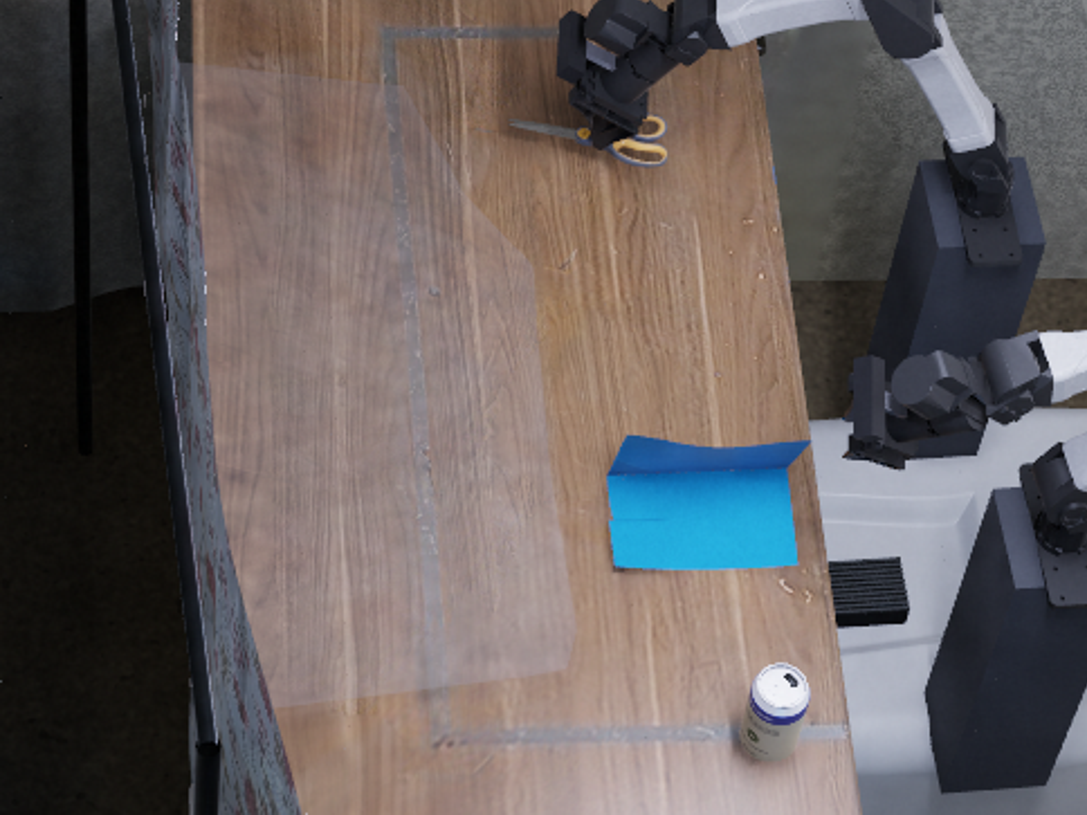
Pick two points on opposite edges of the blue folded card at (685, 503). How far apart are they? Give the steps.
Actual span ≈ 21.4 cm
Edges: (609, 501), (790, 506)
Span in the image = sqrt((790 - 609)^2 + (506 - 501)^2) = 181 px
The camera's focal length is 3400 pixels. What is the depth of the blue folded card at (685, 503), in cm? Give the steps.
Depth = focal length * actual span / span in the image = 3400 * 21.4 / 181 = 402.0 cm
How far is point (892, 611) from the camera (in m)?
4.509
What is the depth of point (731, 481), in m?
4.014
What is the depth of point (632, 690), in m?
3.831
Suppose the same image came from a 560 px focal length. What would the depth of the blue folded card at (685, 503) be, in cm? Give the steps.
Depth = focal length * actual span / span in the image = 560 * 21.4 / 181 = 66.2 cm
